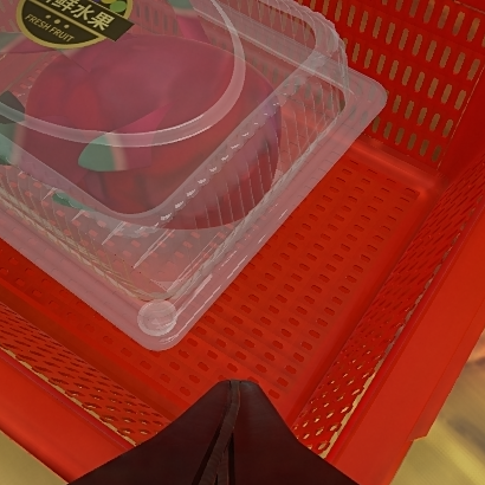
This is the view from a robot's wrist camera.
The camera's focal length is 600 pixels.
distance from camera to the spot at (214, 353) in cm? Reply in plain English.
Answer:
27.6 cm or so.
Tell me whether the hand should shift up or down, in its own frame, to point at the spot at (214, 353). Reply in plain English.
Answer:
Move the gripper down.
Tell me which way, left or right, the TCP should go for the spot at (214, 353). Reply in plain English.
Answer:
Left, no doubt.
